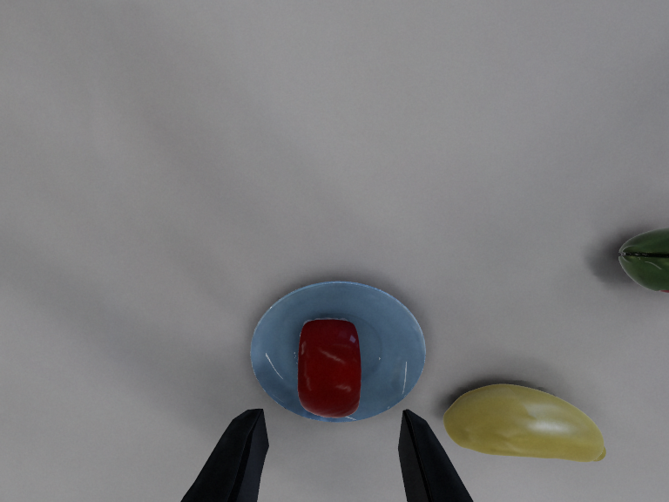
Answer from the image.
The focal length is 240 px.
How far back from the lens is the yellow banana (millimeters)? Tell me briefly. The yellow banana sits 123 mm from the camera.
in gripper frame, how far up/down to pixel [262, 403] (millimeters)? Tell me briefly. Go 39 mm down.
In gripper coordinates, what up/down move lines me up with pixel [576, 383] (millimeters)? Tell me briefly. Go 22 mm down.
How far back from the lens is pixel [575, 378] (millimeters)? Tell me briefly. Pixel [575, 378] sits 146 mm from the camera.
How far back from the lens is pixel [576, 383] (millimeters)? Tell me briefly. Pixel [576, 383] sits 147 mm from the camera.
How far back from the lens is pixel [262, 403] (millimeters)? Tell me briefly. Pixel [262, 403] sits 153 mm from the camera.
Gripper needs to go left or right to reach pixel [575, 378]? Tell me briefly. Measured against the claw, pixel [575, 378] lies right.
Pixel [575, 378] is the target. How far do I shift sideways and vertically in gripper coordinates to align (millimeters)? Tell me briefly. Move 148 mm right and 19 mm down.
